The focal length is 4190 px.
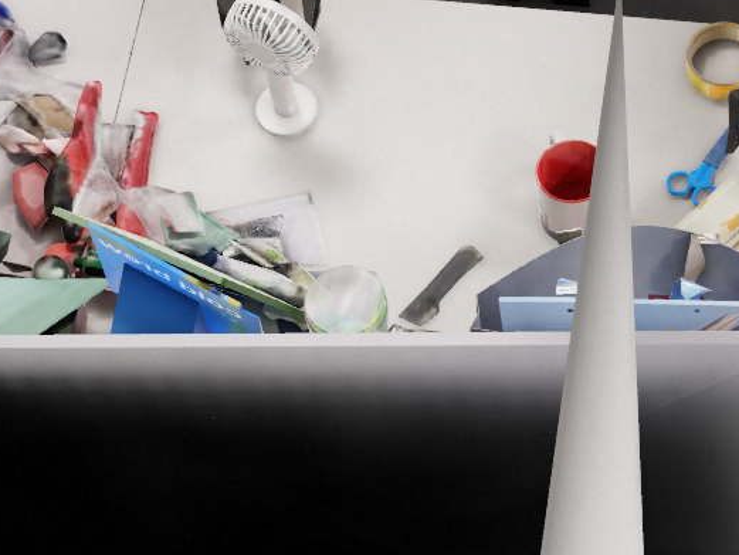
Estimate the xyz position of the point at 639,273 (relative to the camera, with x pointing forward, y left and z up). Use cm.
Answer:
(449.0, -28.9, 0.5)

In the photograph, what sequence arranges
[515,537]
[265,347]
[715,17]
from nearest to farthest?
1. [265,347]
2. [515,537]
3. [715,17]

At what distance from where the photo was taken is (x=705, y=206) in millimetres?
4583

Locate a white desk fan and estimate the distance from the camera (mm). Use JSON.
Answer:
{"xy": [257, 26], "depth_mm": 4678}

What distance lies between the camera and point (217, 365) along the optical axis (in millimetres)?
4388

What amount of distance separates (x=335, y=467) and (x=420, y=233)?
0.320 meters

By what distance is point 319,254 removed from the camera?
185.86 inches

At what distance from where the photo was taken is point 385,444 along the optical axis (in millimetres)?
4502

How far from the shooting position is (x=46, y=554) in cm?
482.5

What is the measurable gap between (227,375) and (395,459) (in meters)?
0.235

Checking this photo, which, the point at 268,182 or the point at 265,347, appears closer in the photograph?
the point at 265,347

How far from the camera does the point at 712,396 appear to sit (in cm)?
433.1

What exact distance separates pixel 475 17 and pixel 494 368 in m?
0.670

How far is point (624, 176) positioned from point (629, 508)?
0.385m

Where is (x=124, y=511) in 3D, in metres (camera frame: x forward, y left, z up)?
(4.709, 0.275, -0.263)

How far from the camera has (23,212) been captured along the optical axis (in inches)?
186.52

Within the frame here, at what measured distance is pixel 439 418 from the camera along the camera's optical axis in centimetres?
443.6

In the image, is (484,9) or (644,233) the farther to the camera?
(484,9)
